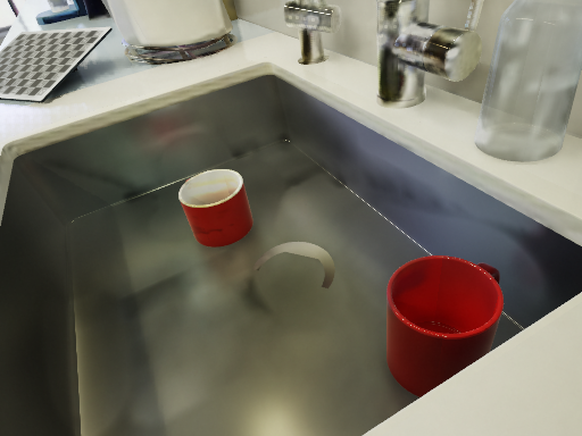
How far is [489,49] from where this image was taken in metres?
0.380

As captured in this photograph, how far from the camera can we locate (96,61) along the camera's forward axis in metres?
0.831

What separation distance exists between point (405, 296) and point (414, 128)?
0.168 m

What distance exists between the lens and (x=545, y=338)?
20.1cm

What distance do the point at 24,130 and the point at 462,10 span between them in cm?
59.5

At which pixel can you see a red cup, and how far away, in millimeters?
(201, 200), 561 millimeters

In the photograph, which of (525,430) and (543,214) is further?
(543,214)

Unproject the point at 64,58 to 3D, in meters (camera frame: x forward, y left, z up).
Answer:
(0.718, 0.419, 0.295)

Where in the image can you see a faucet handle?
[448,49]

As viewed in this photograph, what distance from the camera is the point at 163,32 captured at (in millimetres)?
696

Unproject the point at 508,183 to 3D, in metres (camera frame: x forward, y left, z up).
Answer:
(0.305, -0.171, 0.027)

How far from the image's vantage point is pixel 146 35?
70.5 cm

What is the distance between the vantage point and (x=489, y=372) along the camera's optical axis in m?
0.192

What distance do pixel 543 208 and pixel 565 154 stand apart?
2.73 inches

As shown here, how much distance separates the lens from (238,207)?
0.506 meters

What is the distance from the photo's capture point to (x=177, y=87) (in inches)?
24.01

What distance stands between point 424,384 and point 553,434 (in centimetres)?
15.6

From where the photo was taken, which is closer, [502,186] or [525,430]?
[525,430]

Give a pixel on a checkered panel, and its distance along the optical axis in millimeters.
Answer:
[61,55], 730 millimeters

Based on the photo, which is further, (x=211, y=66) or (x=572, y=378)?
(x=211, y=66)
